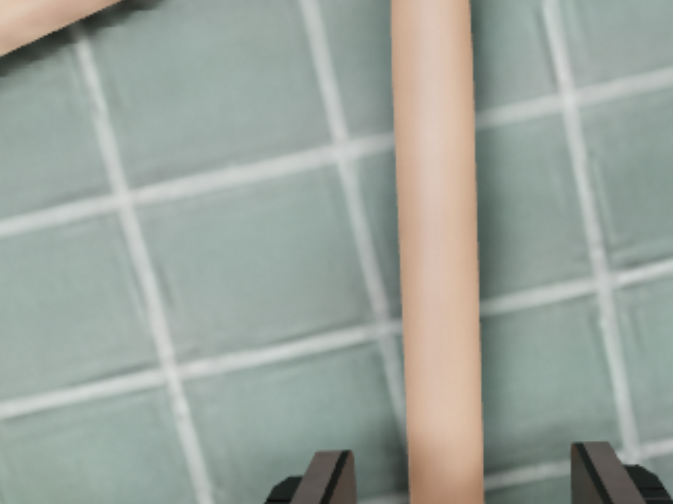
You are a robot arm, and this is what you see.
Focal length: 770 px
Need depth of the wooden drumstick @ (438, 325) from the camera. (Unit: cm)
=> 15 centimetres
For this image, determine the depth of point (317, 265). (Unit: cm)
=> 17 centimetres
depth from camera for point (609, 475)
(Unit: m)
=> 0.13 metres
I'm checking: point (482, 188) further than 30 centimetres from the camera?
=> no
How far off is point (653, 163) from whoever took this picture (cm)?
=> 15 centimetres
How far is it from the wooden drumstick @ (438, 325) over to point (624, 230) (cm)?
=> 5 centimetres
